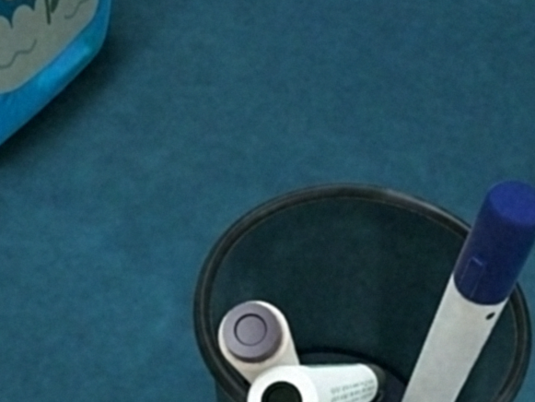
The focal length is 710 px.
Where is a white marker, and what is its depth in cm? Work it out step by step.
Position in the image: (445, 361)
Edge pixels: (418, 358), (465, 378)
Apparent size = sqrt((465 - 418)**2 + (378 - 358)**2) = 51 px
Real size ~ 1.5 cm
Distance = focal length * real size / apparent size = 710 * 1.5 / 51 = 20.9 cm
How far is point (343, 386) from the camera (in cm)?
17.0
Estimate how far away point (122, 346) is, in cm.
28.2
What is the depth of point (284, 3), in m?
0.441
